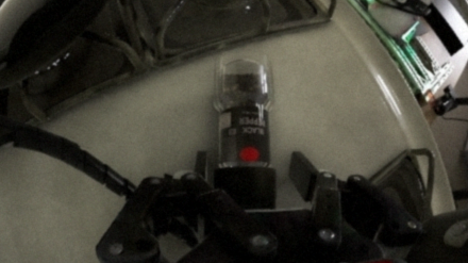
how do i move the hand so it points straight at the stove grate at x=206, y=49, left/right and up/down
Use m.
Answer:
left: 0.032 m, up: 0.084 m
How does the arm need to move the fingertips, in the gripper frame, to reach point x=363, y=25? Use m.
Answer:
right: 0.168 m, up: 0.136 m, forward: 0.098 m
By how much, and which way, is point x=182, y=54 off to the side of the gripper? Use m.
Answer:
left: 0.053 m
